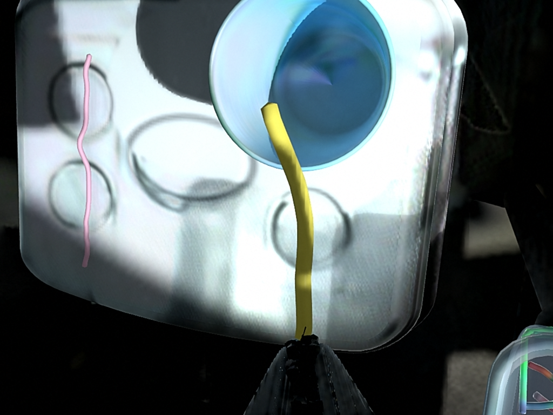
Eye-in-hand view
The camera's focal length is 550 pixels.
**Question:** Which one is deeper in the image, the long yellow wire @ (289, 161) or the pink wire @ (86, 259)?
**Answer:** I'd go with the pink wire.

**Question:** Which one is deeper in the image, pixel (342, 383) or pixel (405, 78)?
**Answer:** I'd go with pixel (405, 78).

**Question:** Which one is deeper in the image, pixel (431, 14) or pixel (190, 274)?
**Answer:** I'd go with pixel (190, 274).

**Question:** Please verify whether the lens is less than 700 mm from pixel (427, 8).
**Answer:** Yes.

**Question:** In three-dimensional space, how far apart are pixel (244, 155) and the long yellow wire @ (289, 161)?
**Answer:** Straight line: 225 mm.

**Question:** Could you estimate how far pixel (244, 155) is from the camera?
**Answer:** The camera is 315 mm from pixel (244, 155).

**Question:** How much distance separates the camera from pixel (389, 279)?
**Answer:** I'd estimate 306 mm.

